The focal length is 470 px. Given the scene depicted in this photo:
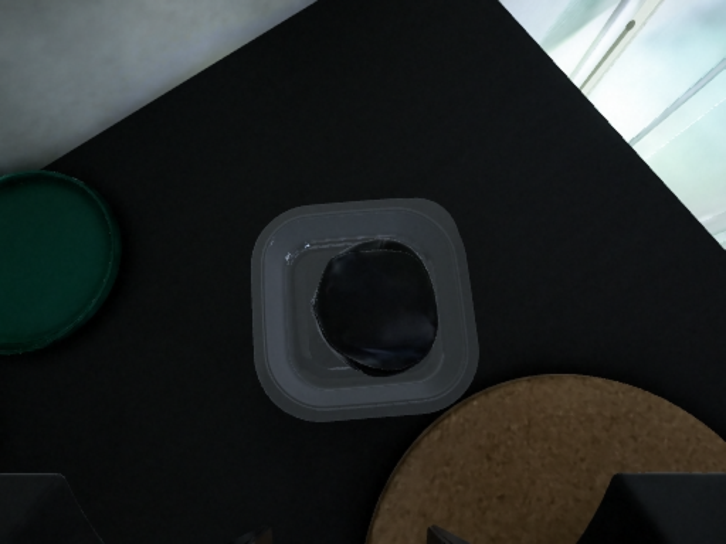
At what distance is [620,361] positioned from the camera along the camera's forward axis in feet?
0.719

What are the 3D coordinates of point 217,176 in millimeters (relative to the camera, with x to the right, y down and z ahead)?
(-74, -49, 241)

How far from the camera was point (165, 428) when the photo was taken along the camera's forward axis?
0.707ft

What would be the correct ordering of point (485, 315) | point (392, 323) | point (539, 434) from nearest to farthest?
point (392, 323) < point (539, 434) < point (485, 315)

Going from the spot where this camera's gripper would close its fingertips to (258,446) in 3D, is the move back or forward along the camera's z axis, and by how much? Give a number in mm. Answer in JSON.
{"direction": "forward", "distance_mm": 68}

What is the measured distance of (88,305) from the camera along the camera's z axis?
225 mm

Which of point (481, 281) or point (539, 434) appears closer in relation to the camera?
point (539, 434)

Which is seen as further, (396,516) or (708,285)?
(708,285)

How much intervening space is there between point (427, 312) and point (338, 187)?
0.292 feet

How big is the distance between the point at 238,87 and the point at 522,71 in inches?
5.96

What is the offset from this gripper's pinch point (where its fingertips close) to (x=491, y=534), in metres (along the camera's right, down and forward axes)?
(0.057, 0.027, 0.050)

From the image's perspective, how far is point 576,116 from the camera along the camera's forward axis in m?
0.245

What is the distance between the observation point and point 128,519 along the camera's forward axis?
20.8 cm

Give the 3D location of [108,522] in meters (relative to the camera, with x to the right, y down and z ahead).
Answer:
(-0.112, 0.110, 0.208)

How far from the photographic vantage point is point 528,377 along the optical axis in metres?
0.213

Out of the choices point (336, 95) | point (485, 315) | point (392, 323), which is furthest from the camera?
point (336, 95)

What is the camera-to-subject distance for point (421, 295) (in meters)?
0.184

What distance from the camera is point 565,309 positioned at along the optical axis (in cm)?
22.4

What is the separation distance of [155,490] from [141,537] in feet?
0.064

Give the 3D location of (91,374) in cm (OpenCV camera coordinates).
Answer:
(-12.7, 4.8, 22.1)

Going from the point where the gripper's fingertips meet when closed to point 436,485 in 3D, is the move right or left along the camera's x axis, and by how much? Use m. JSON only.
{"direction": "right", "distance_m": 0.035}

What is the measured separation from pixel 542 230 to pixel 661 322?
0.070 meters

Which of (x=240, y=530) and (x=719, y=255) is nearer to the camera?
(x=240, y=530)

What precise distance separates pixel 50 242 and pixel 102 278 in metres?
0.033

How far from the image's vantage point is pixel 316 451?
213mm

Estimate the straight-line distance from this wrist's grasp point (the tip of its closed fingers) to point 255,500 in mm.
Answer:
79

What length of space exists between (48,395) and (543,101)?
284mm
